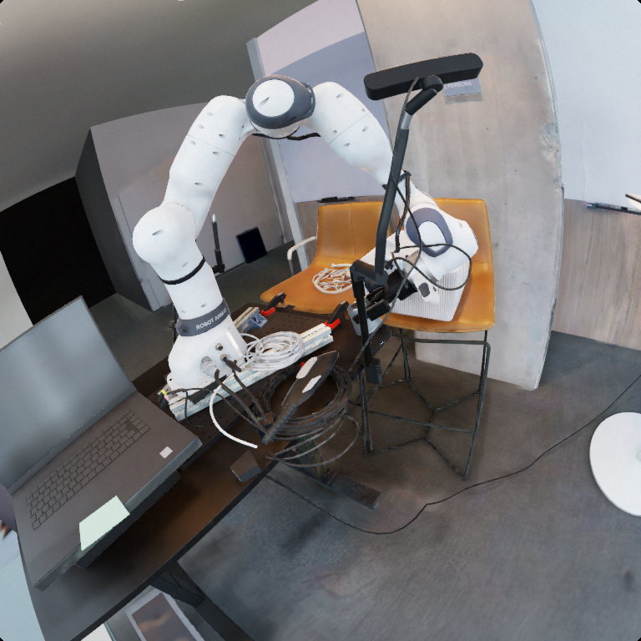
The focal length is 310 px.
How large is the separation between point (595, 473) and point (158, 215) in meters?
1.69

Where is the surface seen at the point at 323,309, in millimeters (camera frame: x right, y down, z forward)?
(10, -40, 1105)

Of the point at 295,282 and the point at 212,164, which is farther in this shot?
the point at 295,282

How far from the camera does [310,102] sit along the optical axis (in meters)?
0.45

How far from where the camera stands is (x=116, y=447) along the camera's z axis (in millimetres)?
438

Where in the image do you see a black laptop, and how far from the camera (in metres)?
[52, 413], 0.439 metres

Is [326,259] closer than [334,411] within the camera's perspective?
No

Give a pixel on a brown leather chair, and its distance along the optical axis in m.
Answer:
(475, 309), 0.843 m

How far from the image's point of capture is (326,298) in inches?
46.02

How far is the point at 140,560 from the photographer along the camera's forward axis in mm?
340

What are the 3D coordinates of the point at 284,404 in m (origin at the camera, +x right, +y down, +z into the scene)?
(-0.070, 0.161, 0.580)

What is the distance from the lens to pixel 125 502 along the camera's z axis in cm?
33.6

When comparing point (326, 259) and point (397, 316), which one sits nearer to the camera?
point (397, 316)

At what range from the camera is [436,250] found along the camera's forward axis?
610 millimetres

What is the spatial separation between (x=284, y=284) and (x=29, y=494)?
117.5 centimetres

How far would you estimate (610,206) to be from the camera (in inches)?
42.20

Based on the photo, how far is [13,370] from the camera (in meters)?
0.39

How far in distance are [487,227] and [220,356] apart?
1016 millimetres

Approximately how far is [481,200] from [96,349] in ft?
4.17
